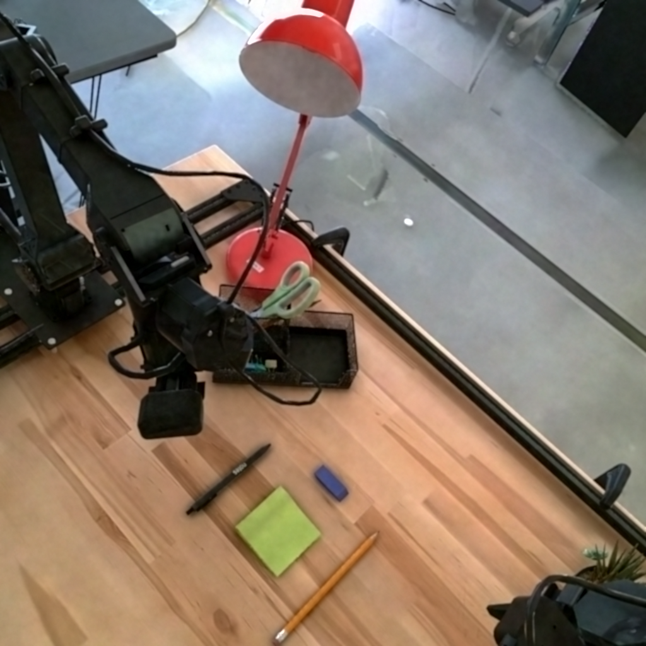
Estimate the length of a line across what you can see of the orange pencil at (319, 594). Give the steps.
True span ≈ 18.7 cm
Edge pixels: (273, 644), (379, 531)
Span in pixels = √((379 − 273)² + (644 − 531)²) = 155 px
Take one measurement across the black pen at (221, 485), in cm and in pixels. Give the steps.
True span ≈ 14.1 cm
Edge pixels: (187, 514), (271, 444)
Span in pixels = √((271 − 187)² + (514 − 444)²) = 109 px
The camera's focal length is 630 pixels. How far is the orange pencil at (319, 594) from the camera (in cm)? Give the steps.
Depth = focal length × true span ÷ span in pixels = 630 × 18.7 ÷ 155 = 76.0 cm
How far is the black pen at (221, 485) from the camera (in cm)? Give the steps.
Depth = focal length × true span ÷ span in pixels = 630 × 14.1 ÷ 109 = 81.5 cm
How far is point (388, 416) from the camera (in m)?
0.921
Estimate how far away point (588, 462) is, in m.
1.911
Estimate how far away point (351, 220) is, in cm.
228.1
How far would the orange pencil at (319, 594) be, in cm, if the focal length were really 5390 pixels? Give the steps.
Depth = focal length × true span ÷ span in pixels = 5390 × 18.7 ÷ 155 = 650.3 cm
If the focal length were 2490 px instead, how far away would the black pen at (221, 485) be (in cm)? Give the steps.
Depth = focal length × true span ÷ span in pixels = 2490 × 14.1 ÷ 109 = 322.1 cm
